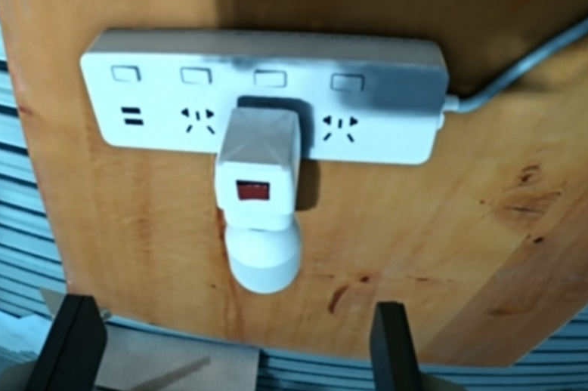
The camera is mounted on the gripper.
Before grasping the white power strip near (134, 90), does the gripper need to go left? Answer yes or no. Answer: yes
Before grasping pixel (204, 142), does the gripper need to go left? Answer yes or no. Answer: yes
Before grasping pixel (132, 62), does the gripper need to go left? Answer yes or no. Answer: yes
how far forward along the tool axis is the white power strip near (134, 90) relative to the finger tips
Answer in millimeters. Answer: 150mm
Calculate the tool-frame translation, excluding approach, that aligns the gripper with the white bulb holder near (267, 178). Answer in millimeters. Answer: right by 6mm; down by 18mm
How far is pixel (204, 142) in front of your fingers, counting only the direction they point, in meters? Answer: 0.155m
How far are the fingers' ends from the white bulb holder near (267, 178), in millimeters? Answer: 92mm
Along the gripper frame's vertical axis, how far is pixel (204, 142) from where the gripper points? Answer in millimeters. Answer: down by 36mm
